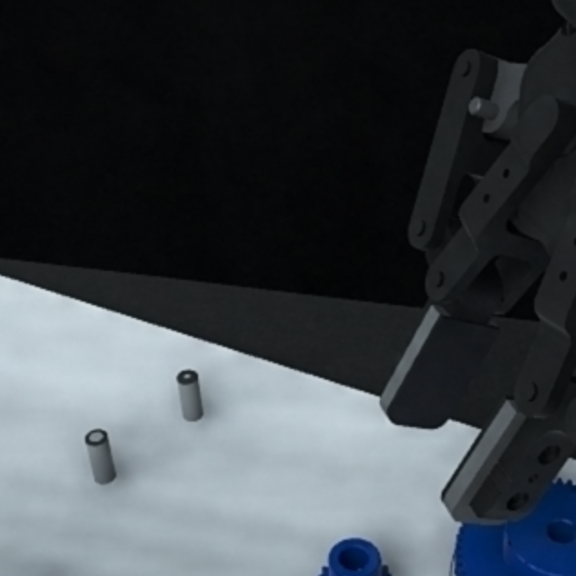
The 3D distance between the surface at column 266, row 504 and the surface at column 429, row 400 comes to 0.079m.
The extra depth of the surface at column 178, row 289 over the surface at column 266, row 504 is 0.109m.
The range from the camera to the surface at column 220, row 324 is 0.462m.
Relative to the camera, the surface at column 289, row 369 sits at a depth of 0.427m.
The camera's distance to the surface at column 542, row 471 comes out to 0.284m.
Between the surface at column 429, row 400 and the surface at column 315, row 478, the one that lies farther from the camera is the surface at column 315, row 478.
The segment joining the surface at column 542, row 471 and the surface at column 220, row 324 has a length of 0.203m.
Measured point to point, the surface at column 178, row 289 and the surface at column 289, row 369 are 0.080m apart.
